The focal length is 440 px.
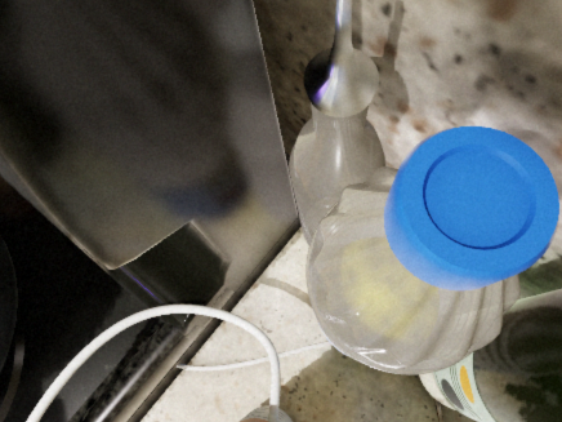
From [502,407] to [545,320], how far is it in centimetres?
5.0

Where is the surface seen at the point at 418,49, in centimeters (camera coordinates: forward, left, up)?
(17.4, -5.6, 6.5)

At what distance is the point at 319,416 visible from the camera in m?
0.337

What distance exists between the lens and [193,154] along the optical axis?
17.1cm

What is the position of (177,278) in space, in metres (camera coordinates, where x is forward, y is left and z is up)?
(0.315, 0.073, -0.048)

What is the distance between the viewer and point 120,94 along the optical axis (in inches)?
4.77

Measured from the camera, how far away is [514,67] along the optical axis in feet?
0.485

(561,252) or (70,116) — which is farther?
(561,252)

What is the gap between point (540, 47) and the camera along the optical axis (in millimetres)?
134

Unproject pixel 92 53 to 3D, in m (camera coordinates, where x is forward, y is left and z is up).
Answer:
(0.106, 0.044, 0.037)

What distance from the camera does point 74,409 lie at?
0.311 meters

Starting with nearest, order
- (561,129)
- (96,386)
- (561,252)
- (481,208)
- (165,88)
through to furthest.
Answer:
(481,208) < (165,88) < (561,129) < (561,252) < (96,386)

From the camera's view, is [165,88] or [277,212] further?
[277,212]

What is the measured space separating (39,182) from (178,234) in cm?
19.3

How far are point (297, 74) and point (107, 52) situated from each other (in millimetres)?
171

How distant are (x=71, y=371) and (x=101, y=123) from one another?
0.672ft

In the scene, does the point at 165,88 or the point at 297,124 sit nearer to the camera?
the point at 165,88

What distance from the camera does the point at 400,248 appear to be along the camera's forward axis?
0.110m

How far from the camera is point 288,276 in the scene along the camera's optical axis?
0.373 metres

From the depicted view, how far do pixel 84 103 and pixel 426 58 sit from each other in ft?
0.427

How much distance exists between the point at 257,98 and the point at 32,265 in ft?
0.852

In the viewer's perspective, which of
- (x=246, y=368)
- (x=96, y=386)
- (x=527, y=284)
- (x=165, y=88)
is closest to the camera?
(x=165, y=88)

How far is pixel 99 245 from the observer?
15.8cm
